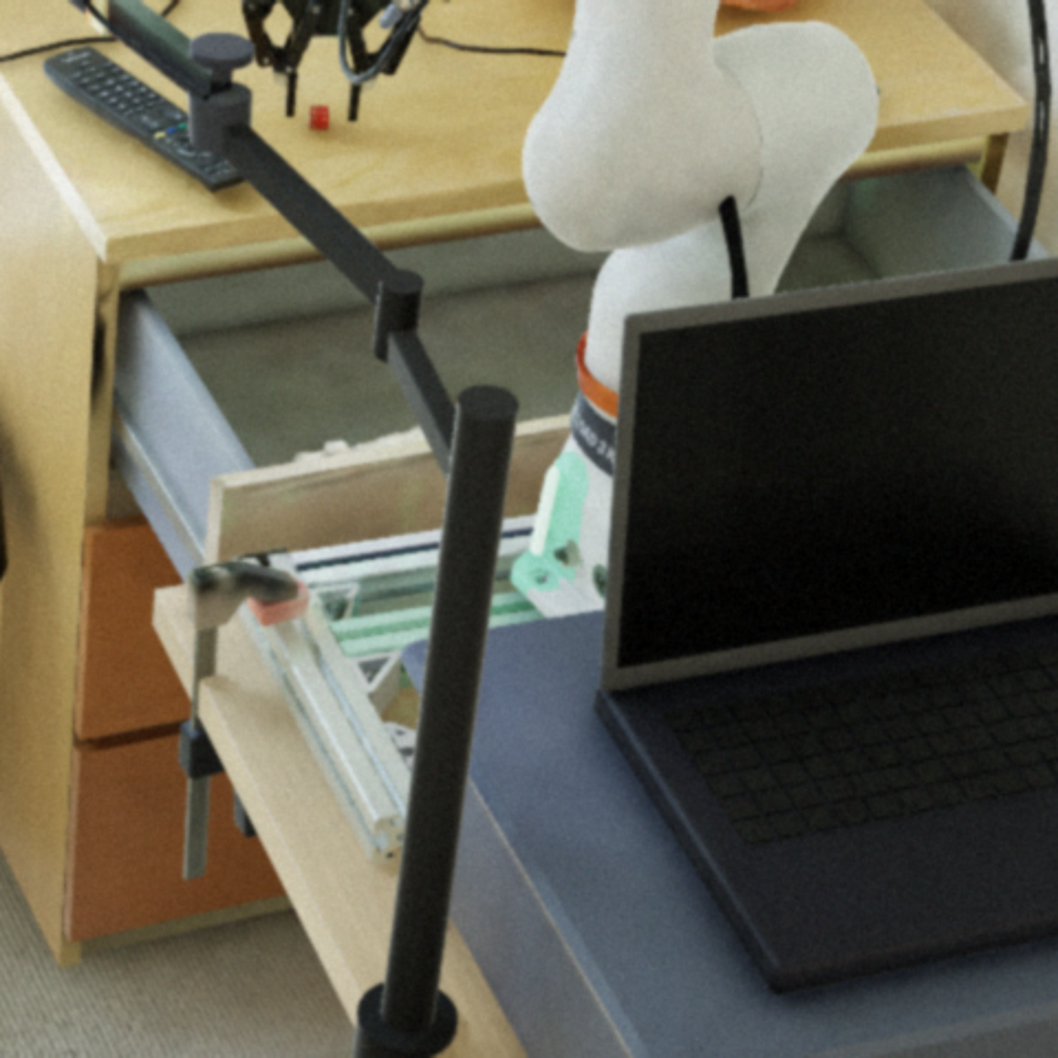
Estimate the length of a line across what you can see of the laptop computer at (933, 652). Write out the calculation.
Physical size ~ 38.0 cm
Endpoints: (855, 282), (996, 949)
Size in the image = sqrt((996 - 855)**2 + (949 - 282)**2) = 682 px
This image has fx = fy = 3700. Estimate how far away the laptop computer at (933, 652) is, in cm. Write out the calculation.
Depth = focal length * physical size / size in the image = 3700 * 38.0 / 682 = 206.2 cm
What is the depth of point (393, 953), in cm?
214.6
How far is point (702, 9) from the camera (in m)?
2.232
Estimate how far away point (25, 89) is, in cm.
289.9
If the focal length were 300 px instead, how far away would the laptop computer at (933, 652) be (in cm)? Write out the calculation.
Depth = focal length * physical size / size in the image = 300 * 38.0 / 682 = 16.7 cm
